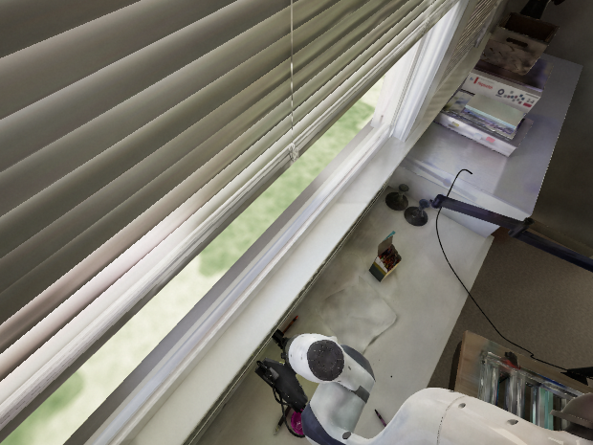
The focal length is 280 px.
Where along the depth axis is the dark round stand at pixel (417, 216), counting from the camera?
Maybe 1.114 m.
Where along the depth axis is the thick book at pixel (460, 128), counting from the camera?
Maybe 1.072 m.
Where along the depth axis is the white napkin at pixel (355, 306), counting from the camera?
Maybe 0.948 m.
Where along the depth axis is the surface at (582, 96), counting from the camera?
Maybe 1.460 m.
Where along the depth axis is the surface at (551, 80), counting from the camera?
Maybe 1.300 m.
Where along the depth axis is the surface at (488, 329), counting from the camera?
Maybe 1.741 m.
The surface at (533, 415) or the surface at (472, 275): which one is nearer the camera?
The surface at (533, 415), by the look of it.
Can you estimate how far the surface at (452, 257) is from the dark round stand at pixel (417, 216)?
About 0.196 m apart.
